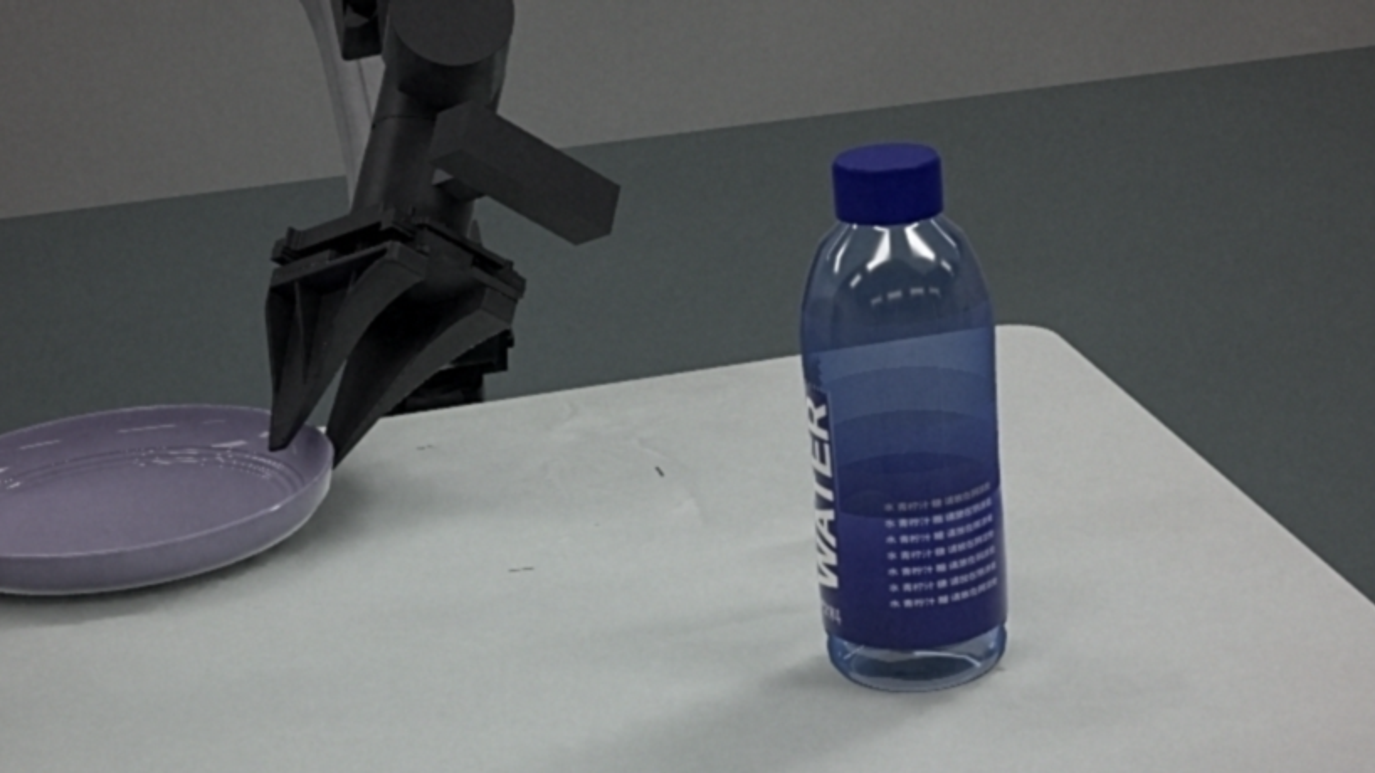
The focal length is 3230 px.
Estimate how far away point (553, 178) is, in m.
1.46
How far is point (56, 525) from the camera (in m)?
1.49
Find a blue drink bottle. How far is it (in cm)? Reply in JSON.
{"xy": [916, 568], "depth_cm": 122.0}
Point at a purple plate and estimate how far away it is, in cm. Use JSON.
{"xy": [84, 488], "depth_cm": 153.4}
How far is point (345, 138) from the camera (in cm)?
174.0
